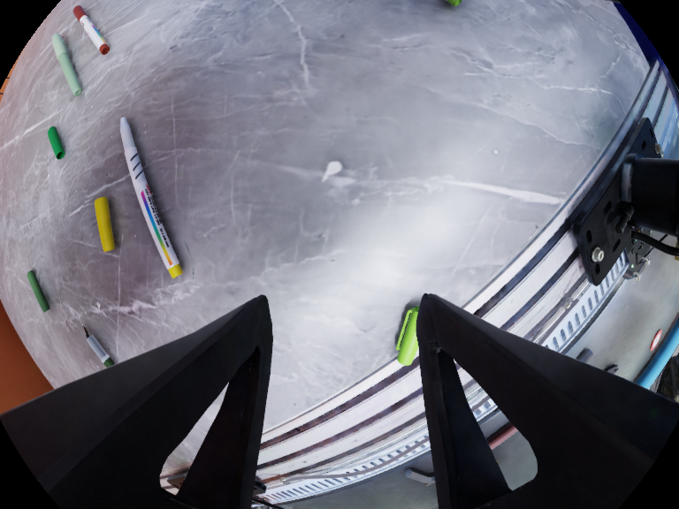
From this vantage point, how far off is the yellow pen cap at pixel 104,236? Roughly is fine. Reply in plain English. The distance from the camera to the yellow pen cap at pixel 104,236 is 14 centimetres.
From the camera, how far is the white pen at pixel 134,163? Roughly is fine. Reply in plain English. In camera coordinates, the white pen at pixel 134,163 has a depth of 13 centimetres.
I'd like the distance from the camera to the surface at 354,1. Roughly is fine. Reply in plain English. The photo places the surface at 354,1 at a depth of 11 centimetres.
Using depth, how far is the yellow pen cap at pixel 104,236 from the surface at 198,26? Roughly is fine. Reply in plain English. A straight line from the yellow pen cap at pixel 104,236 to the surface at 198,26 would be 17 centimetres long.
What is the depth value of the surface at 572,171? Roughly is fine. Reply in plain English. The estimated depth of the surface at 572,171 from the camera is 14 centimetres.
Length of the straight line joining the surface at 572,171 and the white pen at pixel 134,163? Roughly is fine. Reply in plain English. In the real scene, the surface at 572,171 and the white pen at pixel 134,163 are separated by 32 centimetres, point to point.
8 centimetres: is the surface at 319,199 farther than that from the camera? yes
